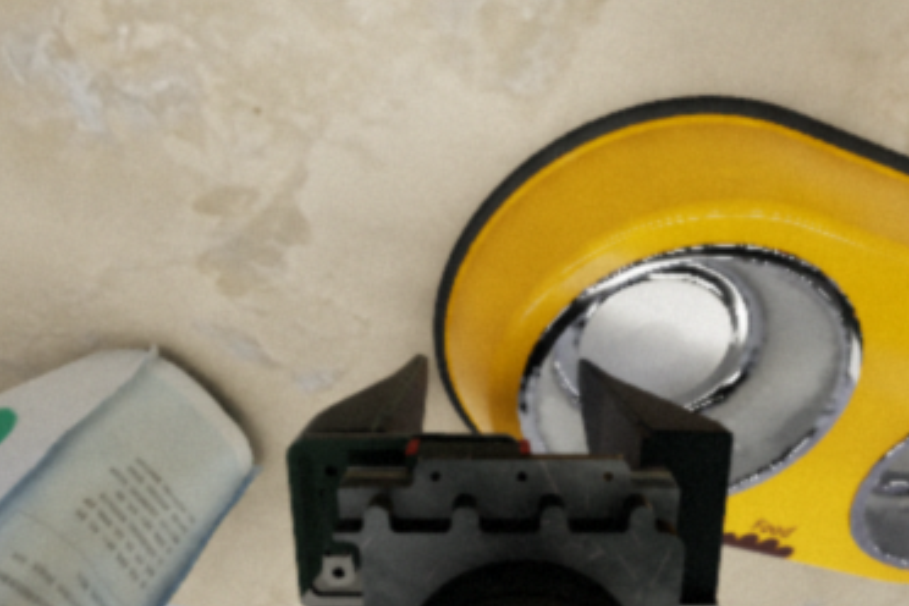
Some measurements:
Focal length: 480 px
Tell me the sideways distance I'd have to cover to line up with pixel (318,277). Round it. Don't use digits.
left eight centimetres
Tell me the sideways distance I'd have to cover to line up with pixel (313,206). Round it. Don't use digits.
left eight centimetres
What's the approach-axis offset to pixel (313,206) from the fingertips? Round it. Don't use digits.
one centimetre
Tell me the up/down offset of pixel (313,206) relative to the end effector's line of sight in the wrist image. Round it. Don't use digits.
up eight centimetres
